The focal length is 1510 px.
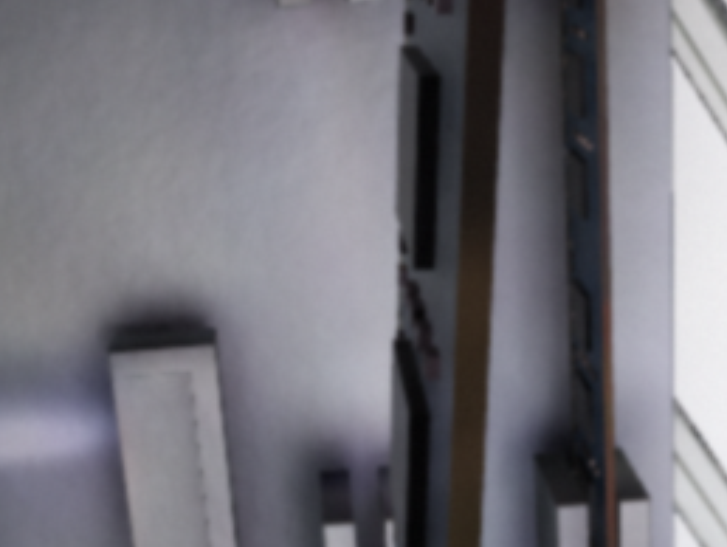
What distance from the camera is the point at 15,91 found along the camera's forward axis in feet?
0.77

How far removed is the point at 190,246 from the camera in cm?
24.1

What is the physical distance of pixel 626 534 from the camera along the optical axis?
232mm

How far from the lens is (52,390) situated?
245 mm

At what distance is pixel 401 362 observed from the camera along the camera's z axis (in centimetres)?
7.5

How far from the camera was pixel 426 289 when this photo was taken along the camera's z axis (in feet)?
0.23

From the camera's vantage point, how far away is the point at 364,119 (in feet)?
0.78

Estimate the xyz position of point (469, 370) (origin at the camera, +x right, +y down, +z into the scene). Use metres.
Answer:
(0.004, 0.004, 0.058)

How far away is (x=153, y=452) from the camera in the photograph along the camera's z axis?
0.24 meters
